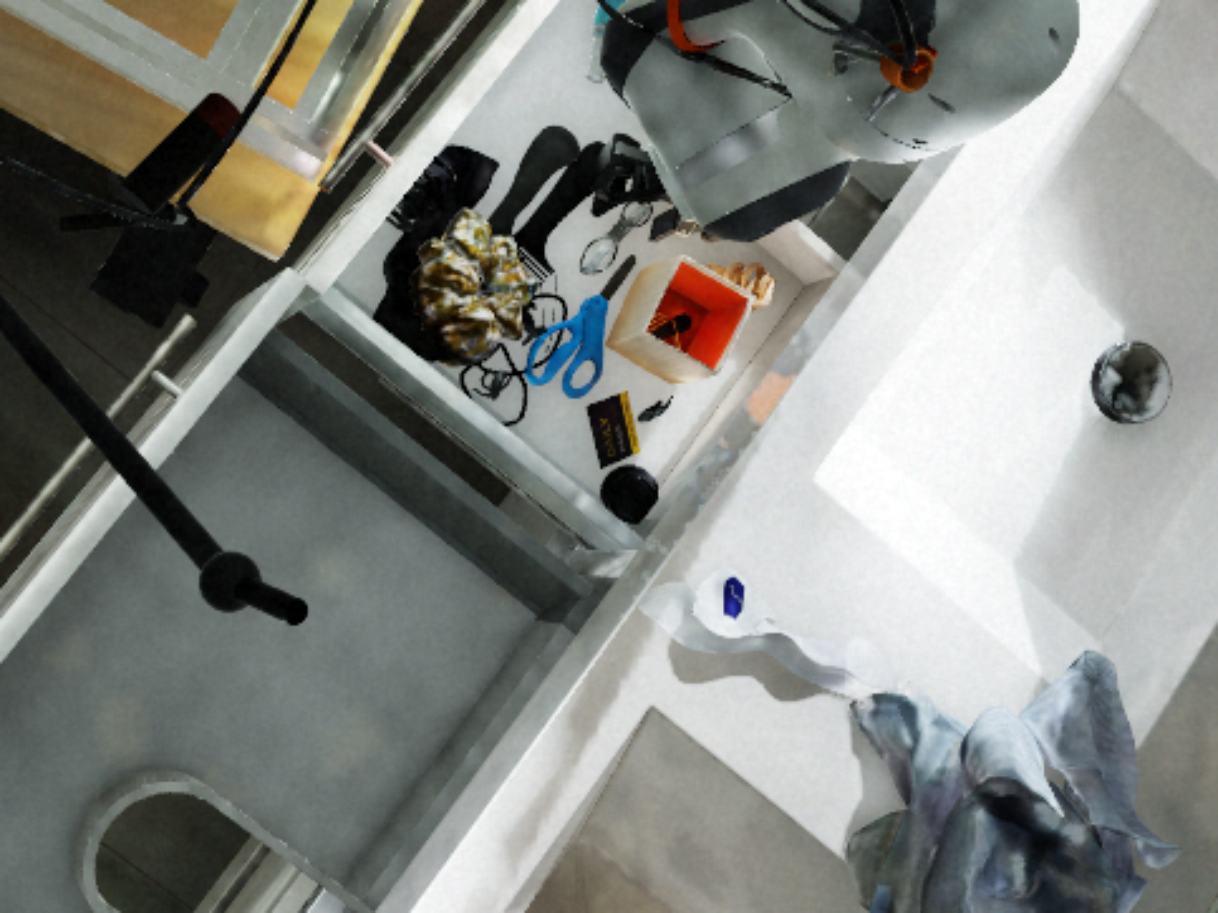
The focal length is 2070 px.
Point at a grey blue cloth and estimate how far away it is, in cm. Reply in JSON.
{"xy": [959, 843], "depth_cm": 136.6}
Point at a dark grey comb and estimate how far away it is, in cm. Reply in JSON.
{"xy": [548, 160], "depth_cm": 167.6}
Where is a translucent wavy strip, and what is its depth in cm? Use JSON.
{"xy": [697, 614], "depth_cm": 139.6}
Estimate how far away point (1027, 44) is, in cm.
105.0
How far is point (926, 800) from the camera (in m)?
1.41
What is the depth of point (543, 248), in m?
1.67
